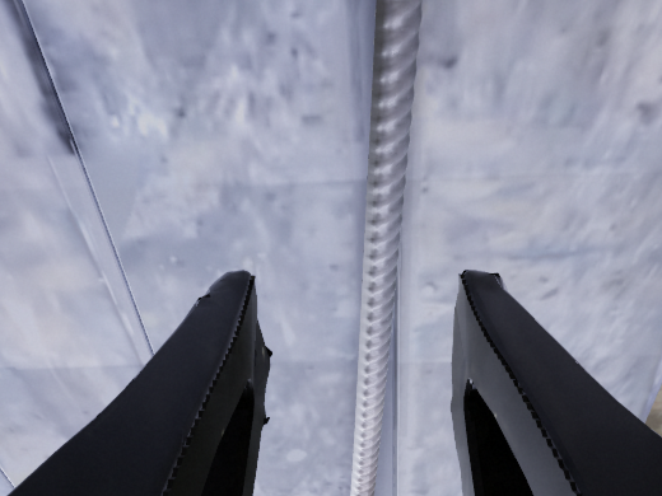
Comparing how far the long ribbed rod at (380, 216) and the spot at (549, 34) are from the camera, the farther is the long ribbed rod at (380, 216).
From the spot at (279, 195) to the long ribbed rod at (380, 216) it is 4cm.
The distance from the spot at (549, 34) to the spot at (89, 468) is 17cm.
